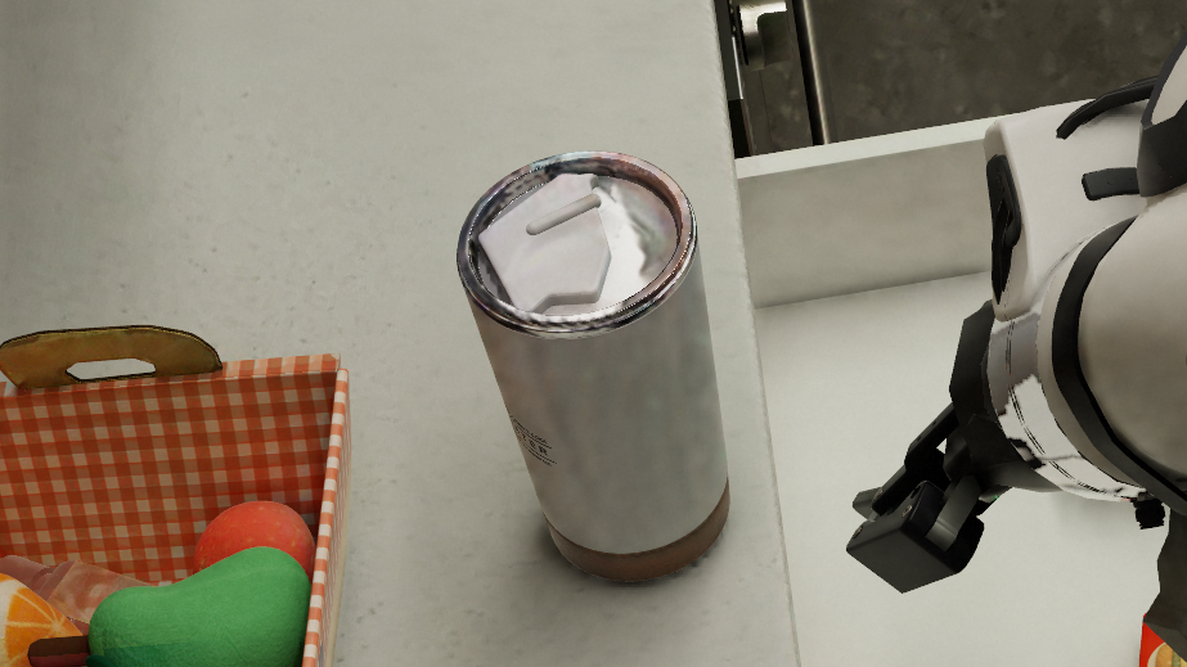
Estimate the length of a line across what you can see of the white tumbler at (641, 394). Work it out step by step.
Actual span ≈ 7.9 cm
Endpoints: (511, 423), (716, 378)
Apparent span = √((716 − 511)² + (423 − 378)²) = 210 px
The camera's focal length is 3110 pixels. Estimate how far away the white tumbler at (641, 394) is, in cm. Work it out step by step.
Distance = focal length × actual span ÷ apparent span = 3110 × 7.9 ÷ 210 = 117.0 cm
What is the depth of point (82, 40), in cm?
147.5
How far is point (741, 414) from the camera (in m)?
1.280
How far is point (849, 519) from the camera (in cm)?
144.1
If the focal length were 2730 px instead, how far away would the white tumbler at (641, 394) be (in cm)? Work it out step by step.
Distance = focal length × actual span ÷ apparent span = 2730 × 7.9 ÷ 210 = 102.7 cm
